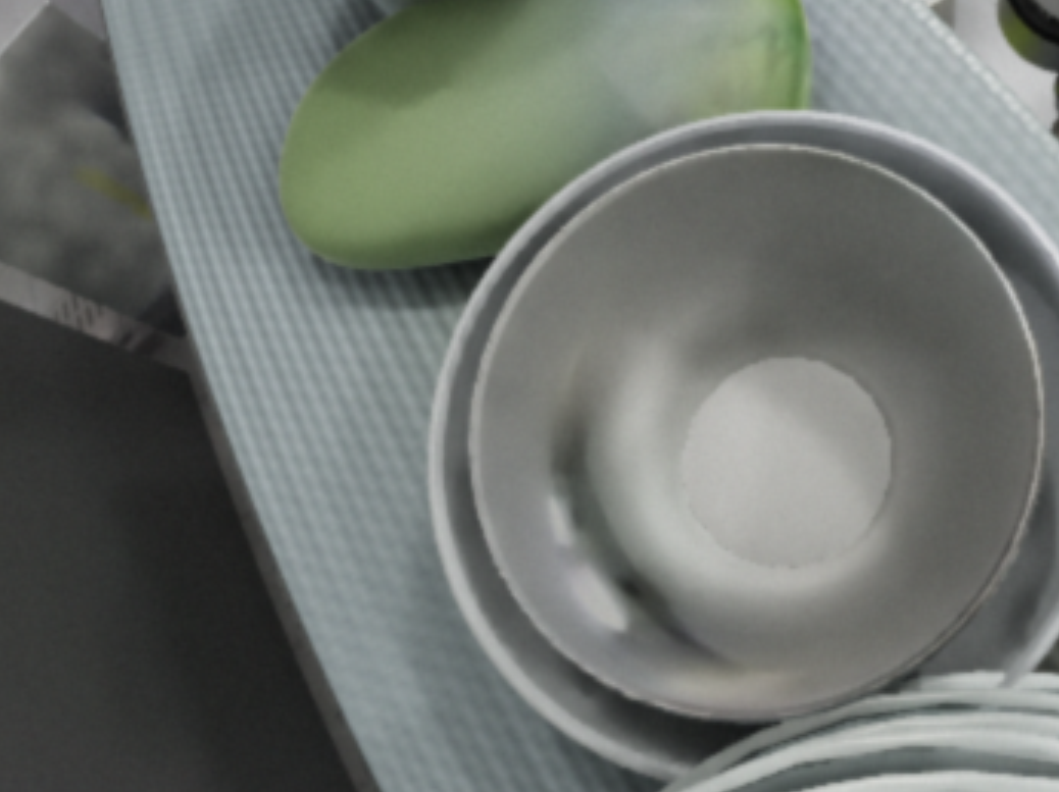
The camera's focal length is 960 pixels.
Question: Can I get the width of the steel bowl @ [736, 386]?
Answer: 13.1 cm

